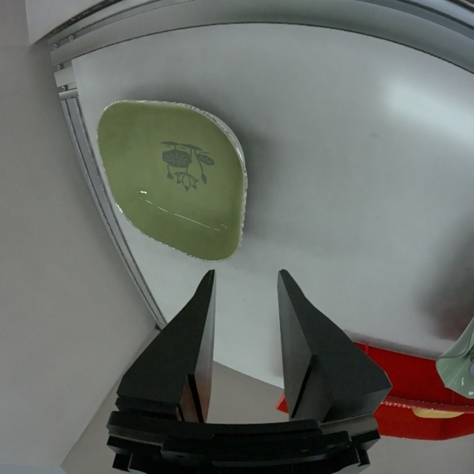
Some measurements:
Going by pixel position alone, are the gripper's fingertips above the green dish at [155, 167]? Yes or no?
No.
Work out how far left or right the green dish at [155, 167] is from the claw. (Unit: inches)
Estimate: 3.3 in to the left.
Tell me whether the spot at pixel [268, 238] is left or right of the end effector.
Right!
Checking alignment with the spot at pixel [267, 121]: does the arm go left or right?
right
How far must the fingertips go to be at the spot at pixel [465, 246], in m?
I'd put it at 0.173 m.
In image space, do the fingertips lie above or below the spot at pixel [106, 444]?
The fingertips appear above the spot at pixel [106, 444] in the picture.
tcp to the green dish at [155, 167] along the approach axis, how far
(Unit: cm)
The green dish at [155, 167] is 11.9 cm ahead.
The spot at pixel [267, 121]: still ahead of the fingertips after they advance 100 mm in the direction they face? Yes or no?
no
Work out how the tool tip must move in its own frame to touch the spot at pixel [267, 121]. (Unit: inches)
Go 0.6 in to the right, 3.6 in up and 2.3 in forward.
